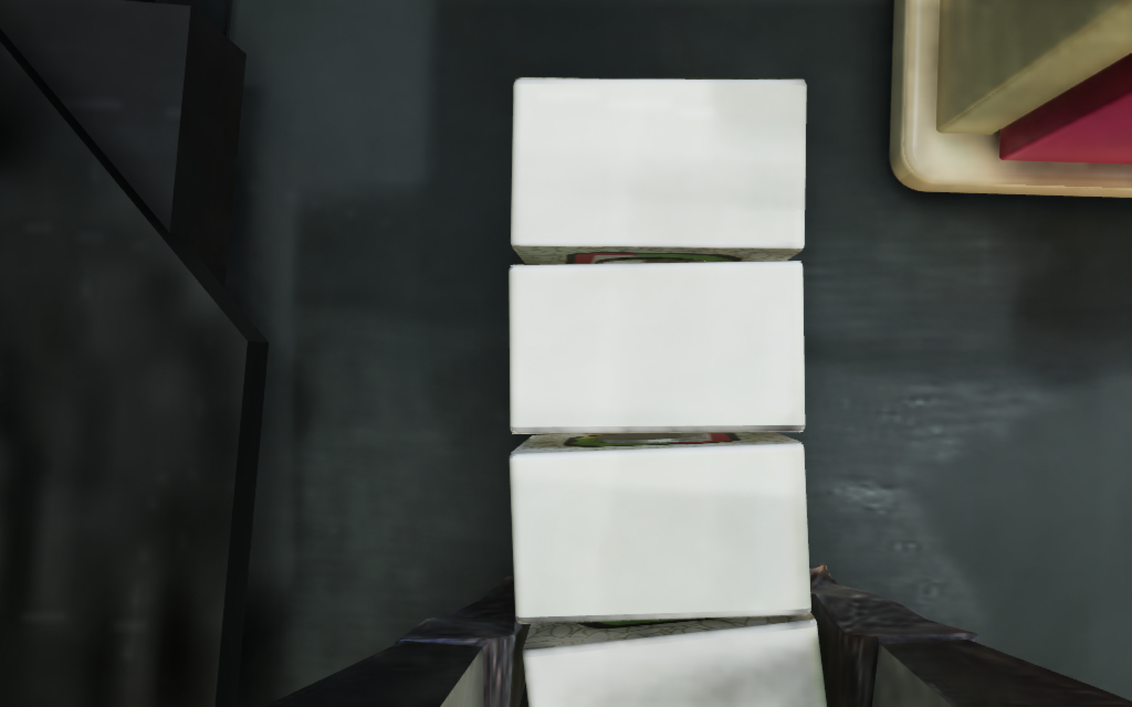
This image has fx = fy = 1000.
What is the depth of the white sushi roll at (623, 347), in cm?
12.2
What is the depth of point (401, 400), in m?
0.18
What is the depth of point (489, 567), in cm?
18.3
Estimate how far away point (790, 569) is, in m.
0.12
